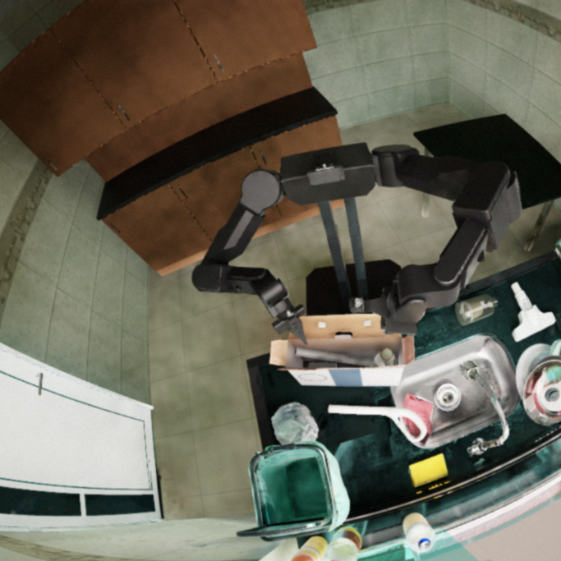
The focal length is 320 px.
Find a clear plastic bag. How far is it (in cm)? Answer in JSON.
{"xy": [286, 428], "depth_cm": 91.3}
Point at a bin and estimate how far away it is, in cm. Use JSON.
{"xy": [264, 534], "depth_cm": 49.3}
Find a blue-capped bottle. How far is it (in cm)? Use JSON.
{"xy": [418, 523], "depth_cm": 54.2}
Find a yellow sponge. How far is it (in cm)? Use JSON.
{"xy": [428, 466], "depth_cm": 79.3}
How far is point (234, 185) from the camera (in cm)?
213.8
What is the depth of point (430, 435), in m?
0.969
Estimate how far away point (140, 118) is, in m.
1.564
